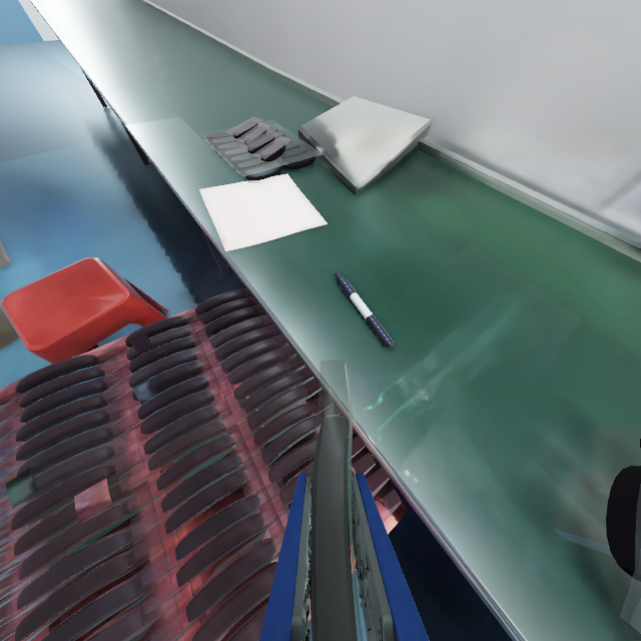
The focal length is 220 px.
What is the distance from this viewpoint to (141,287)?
47.76 inches

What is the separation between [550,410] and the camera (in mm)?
261

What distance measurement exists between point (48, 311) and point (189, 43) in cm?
129.6

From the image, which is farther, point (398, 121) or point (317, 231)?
point (398, 121)

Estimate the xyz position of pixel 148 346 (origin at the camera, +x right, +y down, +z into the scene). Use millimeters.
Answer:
(-242, 36, 309)

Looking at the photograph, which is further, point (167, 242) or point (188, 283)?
point (167, 242)

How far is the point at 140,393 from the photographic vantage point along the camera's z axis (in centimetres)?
27.8

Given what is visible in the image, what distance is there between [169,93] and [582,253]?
115.1 centimetres

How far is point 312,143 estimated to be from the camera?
0.527 metres

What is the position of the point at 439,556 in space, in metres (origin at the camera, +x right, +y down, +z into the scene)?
(0.404, 0.804, 0.748)

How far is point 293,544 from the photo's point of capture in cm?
6.5

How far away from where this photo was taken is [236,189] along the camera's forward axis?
441mm

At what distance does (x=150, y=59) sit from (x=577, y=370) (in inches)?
60.85

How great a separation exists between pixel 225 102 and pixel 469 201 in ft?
2.502

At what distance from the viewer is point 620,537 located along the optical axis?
6.44 inches

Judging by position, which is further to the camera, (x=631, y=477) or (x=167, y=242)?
(x=167, y=242)

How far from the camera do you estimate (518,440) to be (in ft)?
0.794

